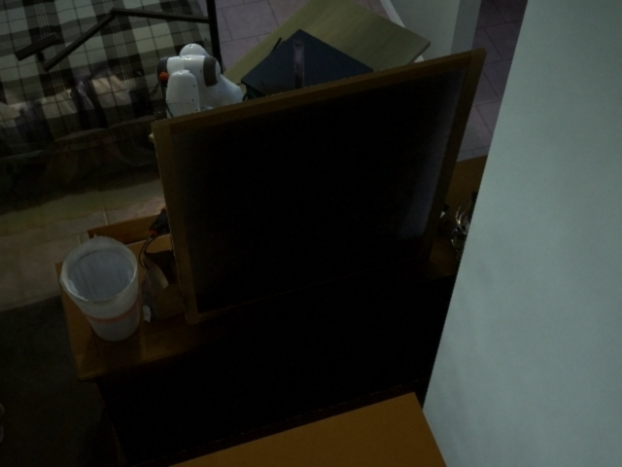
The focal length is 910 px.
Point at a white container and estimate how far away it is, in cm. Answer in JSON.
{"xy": [94, 278], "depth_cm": 304.3}
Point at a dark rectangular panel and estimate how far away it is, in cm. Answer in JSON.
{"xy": [355, 176], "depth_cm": 271.7}
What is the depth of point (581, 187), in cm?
210.5
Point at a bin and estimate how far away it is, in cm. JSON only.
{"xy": [111, 329], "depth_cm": 301.7}
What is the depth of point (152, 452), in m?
3.670
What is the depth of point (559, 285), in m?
2.344
